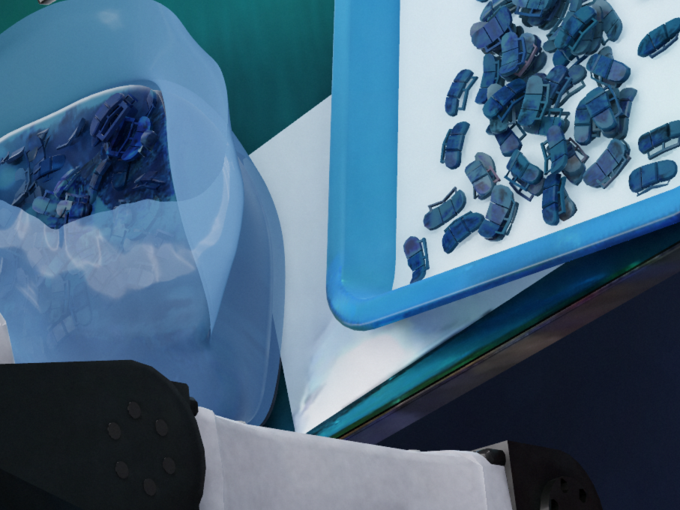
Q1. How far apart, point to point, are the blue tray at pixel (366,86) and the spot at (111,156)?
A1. 16 cm.

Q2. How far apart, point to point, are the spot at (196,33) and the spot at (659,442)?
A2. 73 cm.

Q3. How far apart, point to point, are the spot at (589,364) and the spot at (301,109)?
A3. 80 cm.

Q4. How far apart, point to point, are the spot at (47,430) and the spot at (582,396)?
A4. 142 cm.

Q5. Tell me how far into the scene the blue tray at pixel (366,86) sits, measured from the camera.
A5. 134 cm.

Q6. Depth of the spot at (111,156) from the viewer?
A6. 136 cm.

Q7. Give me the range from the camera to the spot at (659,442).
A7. 207 cm.

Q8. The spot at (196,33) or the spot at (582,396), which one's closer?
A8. The spot at (196,33).

